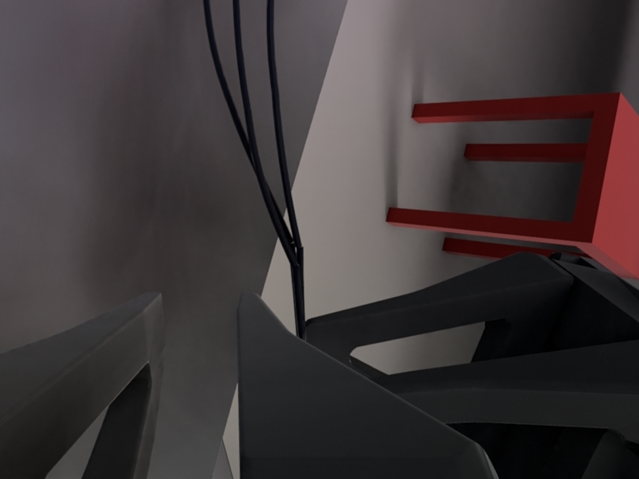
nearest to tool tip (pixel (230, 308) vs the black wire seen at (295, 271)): The black wire seen at (295, 271)
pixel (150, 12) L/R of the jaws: Left
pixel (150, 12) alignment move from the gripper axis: Left by 0.7 in / up by 1.9 in
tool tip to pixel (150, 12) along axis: 2.9 in
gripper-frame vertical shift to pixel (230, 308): Down by 1.5 in
